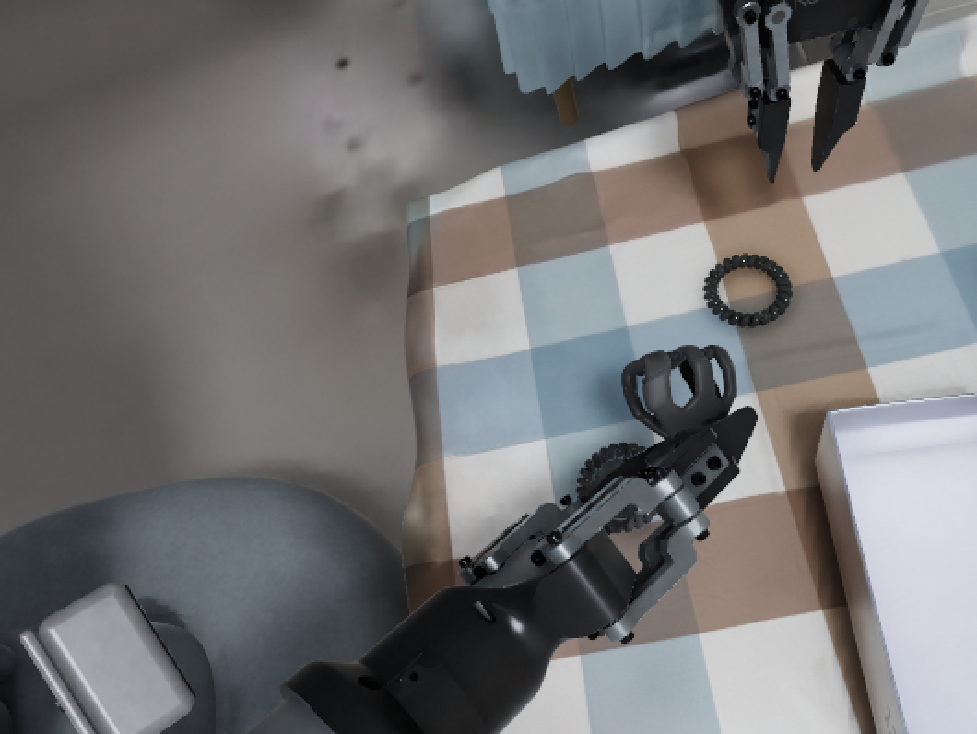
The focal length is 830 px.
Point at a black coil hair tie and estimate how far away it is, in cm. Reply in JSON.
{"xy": [769, 268], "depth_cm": 51.2}
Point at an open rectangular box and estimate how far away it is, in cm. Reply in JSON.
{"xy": [968, 565], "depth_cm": 41.9}
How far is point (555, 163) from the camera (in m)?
0.590
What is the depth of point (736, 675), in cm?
42.3
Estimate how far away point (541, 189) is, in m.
0.587
